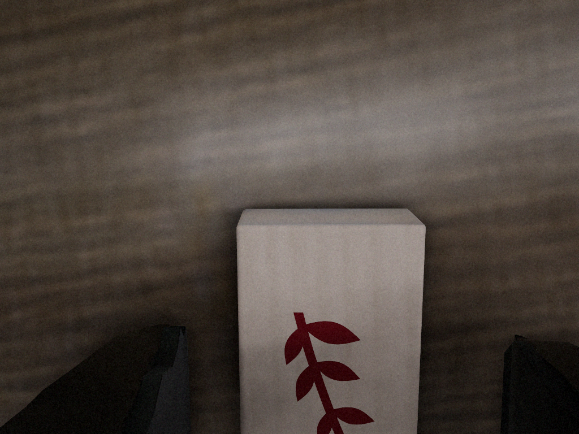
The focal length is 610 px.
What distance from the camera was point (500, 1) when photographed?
0.326 ft

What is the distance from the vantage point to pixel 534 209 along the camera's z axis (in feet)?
0.348

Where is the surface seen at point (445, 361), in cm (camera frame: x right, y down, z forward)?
(2.9, 2.6, 11.2)

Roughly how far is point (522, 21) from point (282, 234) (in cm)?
5.3

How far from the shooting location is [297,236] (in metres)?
0.092

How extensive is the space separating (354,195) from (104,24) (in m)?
0.050

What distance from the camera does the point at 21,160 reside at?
0.104m

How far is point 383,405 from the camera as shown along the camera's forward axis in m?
0.097

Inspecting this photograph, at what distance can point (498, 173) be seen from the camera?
105mm

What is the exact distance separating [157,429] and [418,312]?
0.140 feet

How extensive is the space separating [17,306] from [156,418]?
0.158 ft

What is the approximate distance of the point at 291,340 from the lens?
95mm

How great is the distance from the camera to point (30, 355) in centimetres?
11.1

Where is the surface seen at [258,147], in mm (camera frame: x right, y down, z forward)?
(-5, -12, 104)
